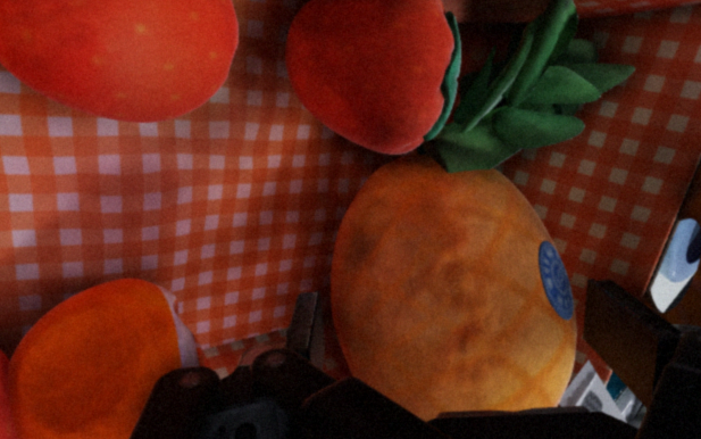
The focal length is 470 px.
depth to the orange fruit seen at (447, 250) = 0.14 metres
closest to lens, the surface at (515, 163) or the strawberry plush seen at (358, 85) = the strawberry plush seen at (358, 85)
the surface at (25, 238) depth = 0.13 metres
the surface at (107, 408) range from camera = 0.11 metres
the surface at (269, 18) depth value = 0.14 metres
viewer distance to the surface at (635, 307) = 0.13 metres
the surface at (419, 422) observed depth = 0.08 metres
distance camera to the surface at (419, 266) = 0.14 metres
